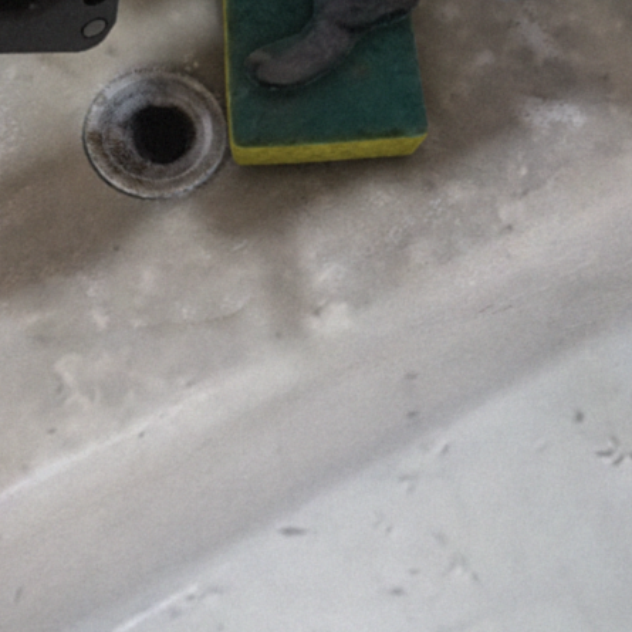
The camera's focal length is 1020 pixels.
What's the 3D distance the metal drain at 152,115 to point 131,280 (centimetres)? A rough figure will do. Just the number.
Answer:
8
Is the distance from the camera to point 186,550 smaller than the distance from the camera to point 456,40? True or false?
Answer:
True
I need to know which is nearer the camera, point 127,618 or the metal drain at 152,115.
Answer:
point 127,618
